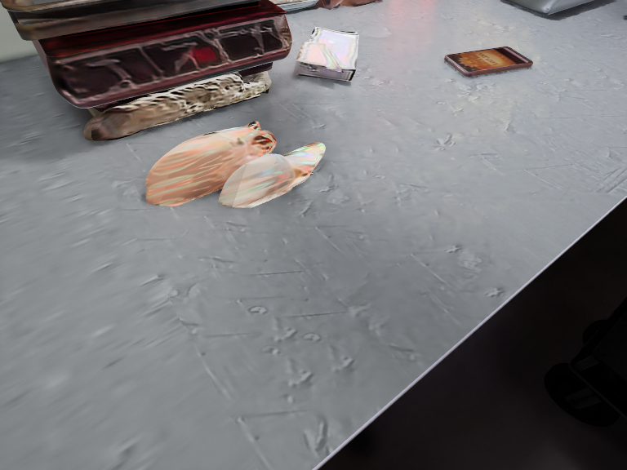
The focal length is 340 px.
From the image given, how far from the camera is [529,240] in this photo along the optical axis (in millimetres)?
409

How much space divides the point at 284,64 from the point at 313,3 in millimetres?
309

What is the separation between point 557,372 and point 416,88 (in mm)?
975

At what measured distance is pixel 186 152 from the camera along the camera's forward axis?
1.300ft

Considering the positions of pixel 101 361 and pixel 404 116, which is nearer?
pixel 101 361

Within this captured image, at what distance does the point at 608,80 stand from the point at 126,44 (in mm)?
870

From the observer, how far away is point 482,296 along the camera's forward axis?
35.7cm

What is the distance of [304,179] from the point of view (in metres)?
0.440

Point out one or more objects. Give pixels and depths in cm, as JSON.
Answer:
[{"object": "raw meat scraps", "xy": [251, 191], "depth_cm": 41.2}, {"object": "smartphone", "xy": [497, 64], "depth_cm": 68.2}, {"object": "long flat slab", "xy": [128, 120], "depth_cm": 47.2}, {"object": "white pack", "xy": [342, 39], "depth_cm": 66.4}]

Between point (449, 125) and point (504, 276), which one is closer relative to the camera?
point (504, 276)

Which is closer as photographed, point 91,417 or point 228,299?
point 91,417

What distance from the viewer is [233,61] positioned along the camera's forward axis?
0.498 metres

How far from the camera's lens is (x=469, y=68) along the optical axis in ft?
2.170

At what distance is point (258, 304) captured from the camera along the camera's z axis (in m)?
0.336

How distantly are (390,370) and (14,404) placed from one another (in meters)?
0.307

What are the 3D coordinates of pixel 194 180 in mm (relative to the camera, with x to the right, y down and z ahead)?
(-141, -65, 407)

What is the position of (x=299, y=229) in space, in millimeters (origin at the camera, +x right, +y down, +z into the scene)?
(-17, -6, 399)

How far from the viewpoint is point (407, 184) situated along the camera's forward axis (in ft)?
1.503
